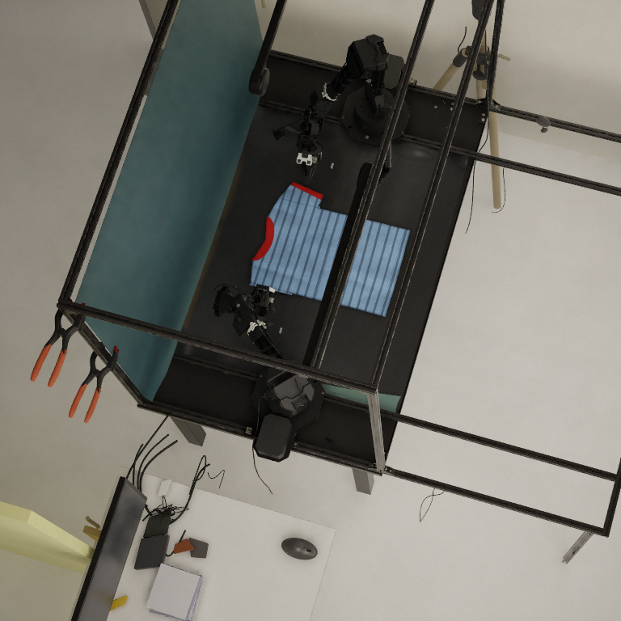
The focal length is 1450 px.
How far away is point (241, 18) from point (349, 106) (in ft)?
1.619

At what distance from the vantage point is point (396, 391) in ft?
14.100

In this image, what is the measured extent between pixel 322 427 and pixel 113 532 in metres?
0.709

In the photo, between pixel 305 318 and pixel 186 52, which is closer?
pixel 186 52

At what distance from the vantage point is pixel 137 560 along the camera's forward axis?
4.202 metres

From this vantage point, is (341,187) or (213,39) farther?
(341,187)

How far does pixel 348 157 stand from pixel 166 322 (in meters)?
0.781

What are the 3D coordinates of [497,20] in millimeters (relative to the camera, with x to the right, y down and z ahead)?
(512, -793, 3979)

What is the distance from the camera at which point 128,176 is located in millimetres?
3543

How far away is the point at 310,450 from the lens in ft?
13.919

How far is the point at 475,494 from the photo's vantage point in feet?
13.695

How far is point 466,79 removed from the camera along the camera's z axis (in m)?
3.455

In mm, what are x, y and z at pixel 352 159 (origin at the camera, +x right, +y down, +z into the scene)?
(132, -468, 4515)

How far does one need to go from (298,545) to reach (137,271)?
938 millimetres

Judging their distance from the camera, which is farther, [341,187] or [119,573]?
[341,187]

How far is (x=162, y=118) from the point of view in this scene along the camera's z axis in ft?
12.117

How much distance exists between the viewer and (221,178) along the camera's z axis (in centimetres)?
446.5
